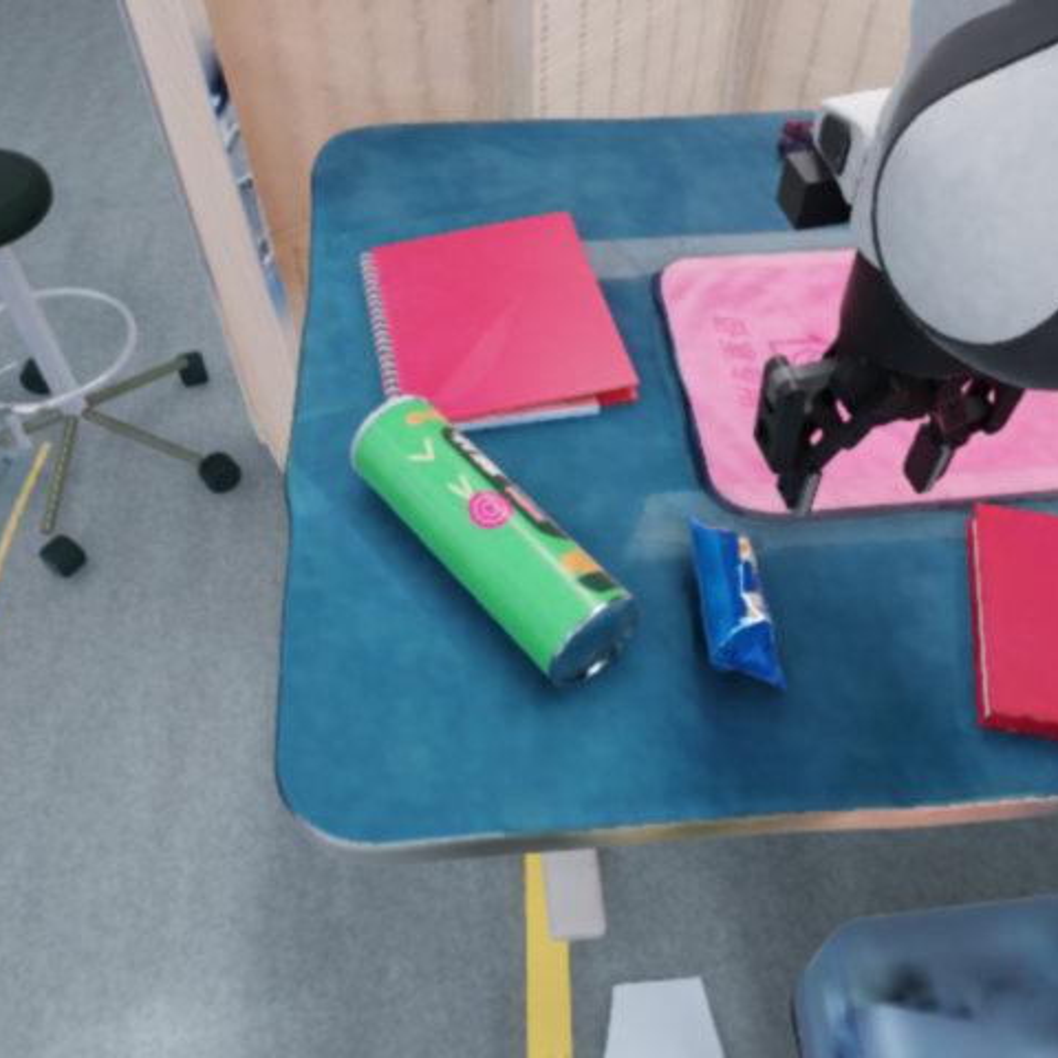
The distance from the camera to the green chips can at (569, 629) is 53.7 cm.
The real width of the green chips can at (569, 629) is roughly 6.3 cm.
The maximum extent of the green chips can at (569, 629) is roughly 21.2 cm.
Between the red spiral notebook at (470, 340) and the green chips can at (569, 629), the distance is 30.2 cm.
